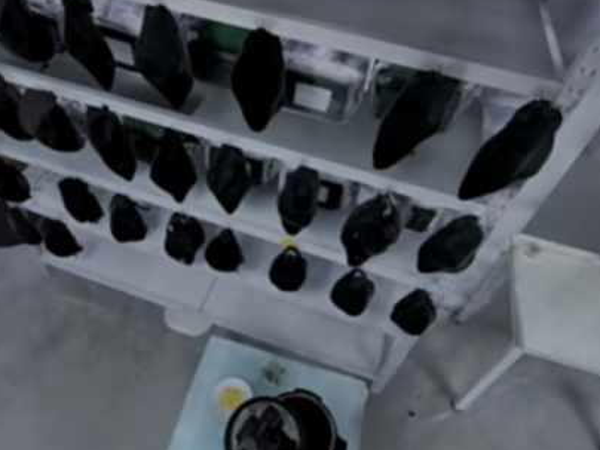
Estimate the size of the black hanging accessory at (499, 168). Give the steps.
Actual size ~ 31.6 cm
Opposite edges: (468, 200), (558, 110)
Apparent size = sqrt((558 - 468)**2 + (200 - 110)**2) = 127 px
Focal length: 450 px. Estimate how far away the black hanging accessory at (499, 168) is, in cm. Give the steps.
Depth = focal length * actual size / apparent size = 450 * 31.6 / 127 = 112.0 cm
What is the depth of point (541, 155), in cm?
110.2
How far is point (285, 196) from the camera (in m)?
1.431
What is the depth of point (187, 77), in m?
1.307
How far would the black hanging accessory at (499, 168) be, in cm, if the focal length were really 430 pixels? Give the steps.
Depth = focal length * actual size / apparent size = 430 * 31.6 / 127 = 107.0 cm
